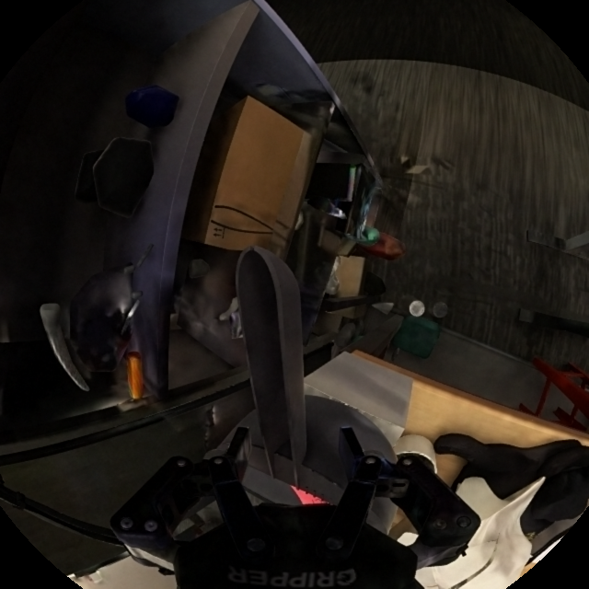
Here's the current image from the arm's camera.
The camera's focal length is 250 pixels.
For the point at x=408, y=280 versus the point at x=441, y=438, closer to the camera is the point at x=441, y=438.
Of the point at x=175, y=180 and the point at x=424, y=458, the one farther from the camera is the point at x=175, y=180.
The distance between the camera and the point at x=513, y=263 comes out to 947 millimeters.
